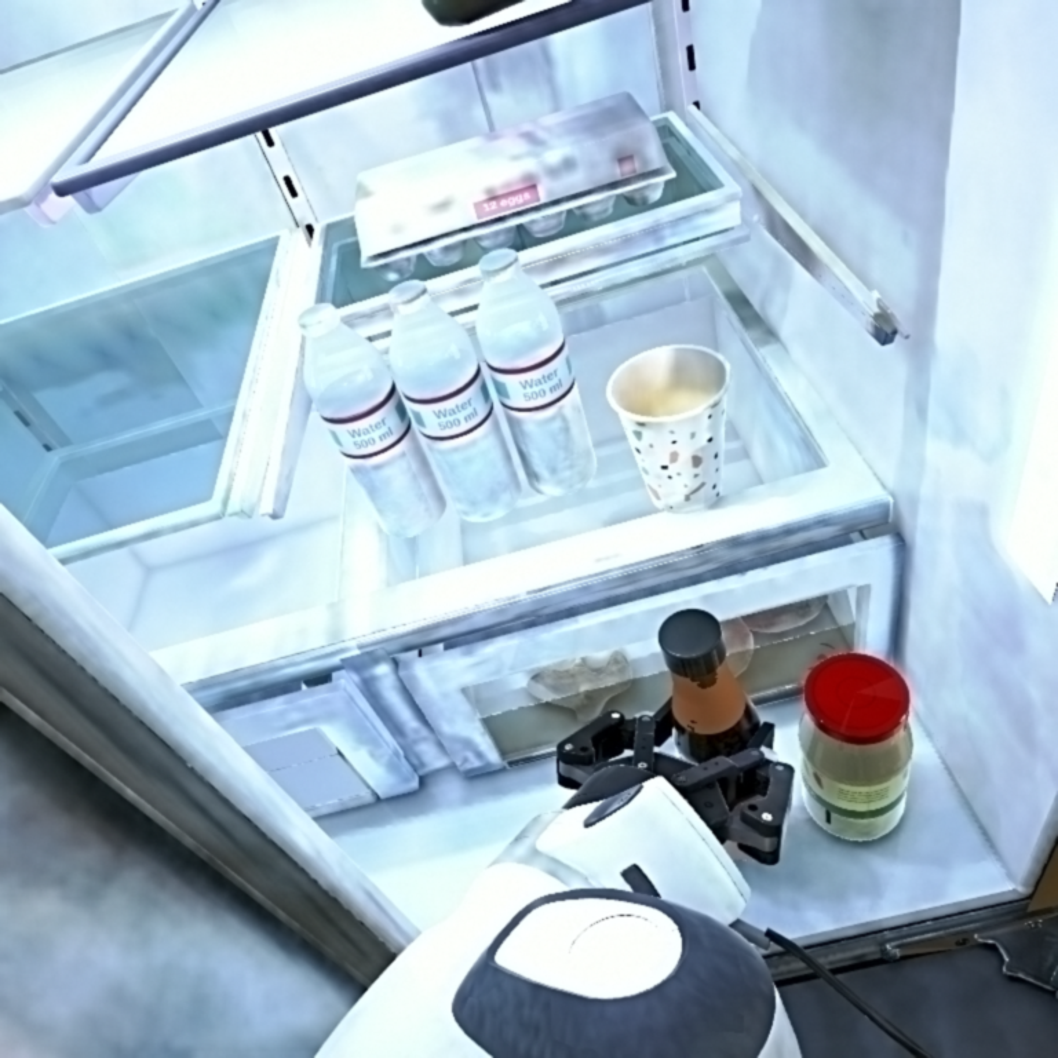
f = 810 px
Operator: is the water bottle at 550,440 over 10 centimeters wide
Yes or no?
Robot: no
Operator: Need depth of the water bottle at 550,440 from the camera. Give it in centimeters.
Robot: 63.4 centimeters
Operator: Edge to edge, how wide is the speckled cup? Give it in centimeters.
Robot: 7.5 centimeters
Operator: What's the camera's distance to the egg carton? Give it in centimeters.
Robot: 60.6 centimeters
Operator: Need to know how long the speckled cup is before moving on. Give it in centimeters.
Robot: 12.4 centimeters
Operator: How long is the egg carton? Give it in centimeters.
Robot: 23.9 centimeters
